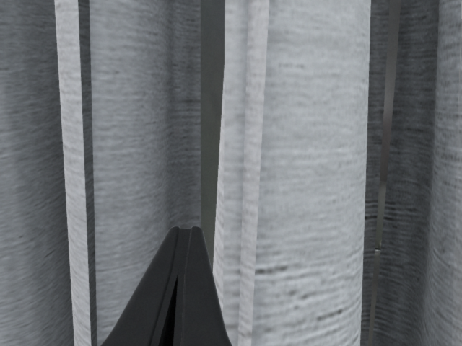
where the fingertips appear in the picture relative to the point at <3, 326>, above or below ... above
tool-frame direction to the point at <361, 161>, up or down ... down
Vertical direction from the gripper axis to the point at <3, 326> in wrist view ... down
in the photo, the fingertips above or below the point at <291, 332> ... above
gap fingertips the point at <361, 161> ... 0.089 m
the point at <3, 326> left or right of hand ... left
